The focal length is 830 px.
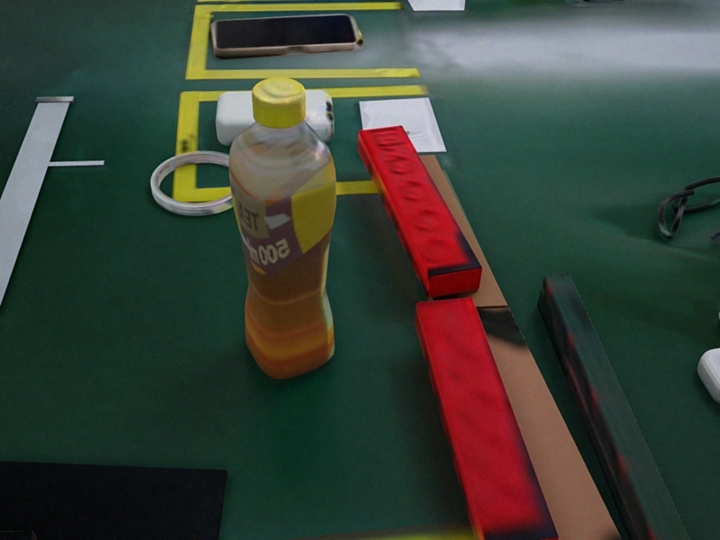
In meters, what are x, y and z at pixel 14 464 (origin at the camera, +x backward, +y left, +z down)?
(-0.542, 0.226, 0.127)

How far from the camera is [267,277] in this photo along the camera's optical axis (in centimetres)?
54.5

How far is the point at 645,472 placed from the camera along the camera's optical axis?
51.5cm

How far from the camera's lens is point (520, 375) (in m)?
0.590

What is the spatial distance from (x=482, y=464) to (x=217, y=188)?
0.398 metres

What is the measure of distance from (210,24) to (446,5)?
0.308 meters

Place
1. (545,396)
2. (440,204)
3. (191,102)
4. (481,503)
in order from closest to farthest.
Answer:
(481,503) → (545,396) → (440,204) → (191,102)

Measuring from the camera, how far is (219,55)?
965 mm

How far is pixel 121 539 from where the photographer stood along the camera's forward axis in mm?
509

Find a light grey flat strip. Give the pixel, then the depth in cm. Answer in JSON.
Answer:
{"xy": [15, 191], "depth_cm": 76.7}

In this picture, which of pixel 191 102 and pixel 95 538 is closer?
pixel 95 538

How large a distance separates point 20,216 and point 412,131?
0.388 metres

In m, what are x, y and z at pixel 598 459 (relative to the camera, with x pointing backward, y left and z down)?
(-0.562, -0.161, 0.128)

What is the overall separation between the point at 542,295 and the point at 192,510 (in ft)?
1.028

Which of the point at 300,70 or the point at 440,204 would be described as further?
the point at 300,70

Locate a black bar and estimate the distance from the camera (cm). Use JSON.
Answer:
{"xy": [572, 323], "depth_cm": 61.1}

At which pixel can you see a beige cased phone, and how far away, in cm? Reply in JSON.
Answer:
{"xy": [322, 39], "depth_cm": 99.1}

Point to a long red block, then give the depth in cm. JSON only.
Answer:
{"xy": [500, 439], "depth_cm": 52.0}

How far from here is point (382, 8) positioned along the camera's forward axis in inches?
42.62

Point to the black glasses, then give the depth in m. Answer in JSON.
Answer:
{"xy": [687, 193], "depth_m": 0.755}

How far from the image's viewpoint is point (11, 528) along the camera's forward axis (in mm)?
512

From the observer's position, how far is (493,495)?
1.608ft

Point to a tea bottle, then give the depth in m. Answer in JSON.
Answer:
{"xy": [279, 172], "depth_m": 0.489}
